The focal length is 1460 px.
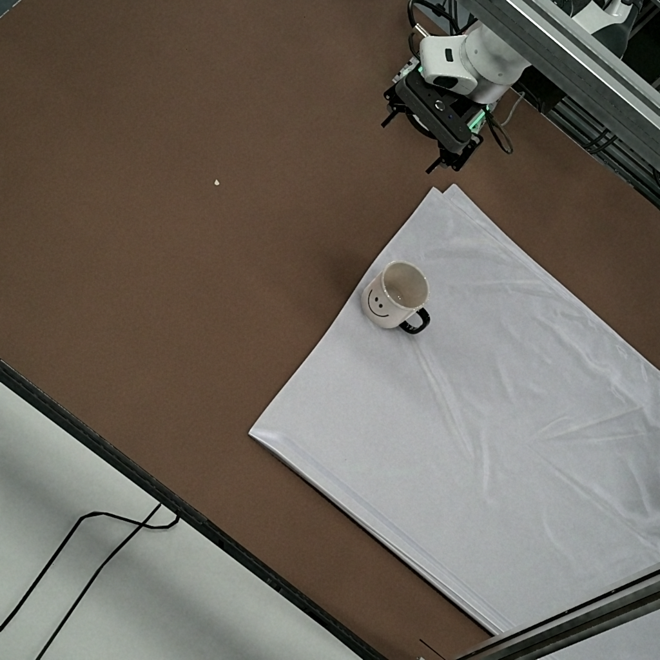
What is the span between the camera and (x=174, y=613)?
7.217 ft

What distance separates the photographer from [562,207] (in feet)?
9.508

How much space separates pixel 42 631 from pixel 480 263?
109.4 centimetres

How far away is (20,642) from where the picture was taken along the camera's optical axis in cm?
208.0

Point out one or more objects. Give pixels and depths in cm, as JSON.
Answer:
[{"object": "white mug", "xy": [383, 301], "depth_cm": 250.9}]

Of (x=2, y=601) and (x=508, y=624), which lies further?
(x=508, y=624)

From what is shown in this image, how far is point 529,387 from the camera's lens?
8.751ft

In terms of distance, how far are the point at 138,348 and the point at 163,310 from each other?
85mm

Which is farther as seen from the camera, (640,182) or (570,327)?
(640,182)

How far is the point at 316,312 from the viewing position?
252.9cm

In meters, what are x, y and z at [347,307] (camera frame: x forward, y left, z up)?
(2.555, -0.031, 0.040)

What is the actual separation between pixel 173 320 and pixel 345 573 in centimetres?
49.6

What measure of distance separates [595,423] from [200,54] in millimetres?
989

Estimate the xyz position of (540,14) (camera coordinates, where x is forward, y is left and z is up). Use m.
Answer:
(1.339, -0.192, 0.289)

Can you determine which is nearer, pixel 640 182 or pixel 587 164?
pixel 587 164

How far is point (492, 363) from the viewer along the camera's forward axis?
2651mm

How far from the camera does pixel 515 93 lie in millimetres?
2973

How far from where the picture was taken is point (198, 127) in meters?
2.581
